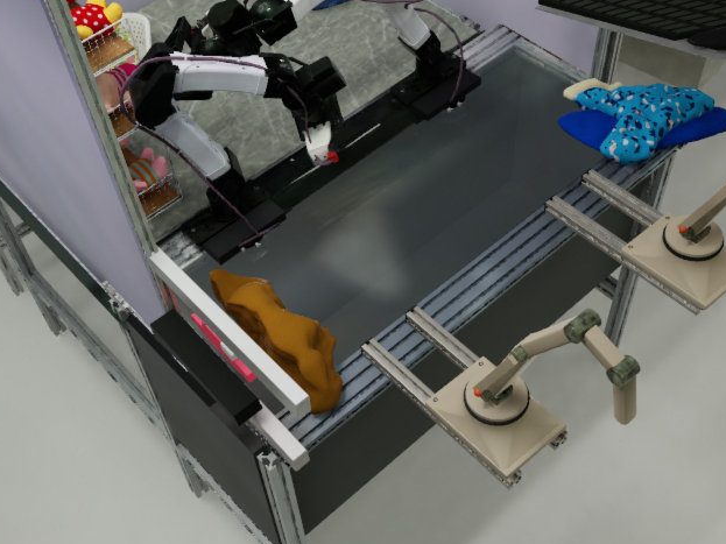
[request] From the camera's point of view, which is nearer: the turquoise garment at (685, 104) or pixel (711, 235)?
[reply] pixel (711, 235)
[request] Guess how far pixel (263, 426) is from the lens. Give it in meters. Leave out the unit.
[reply] 1.58
[request] How far does pixel (268, 122) lie from the point of view of this shot? Give it in meters. Leave out the unit.
[reply] 2.26
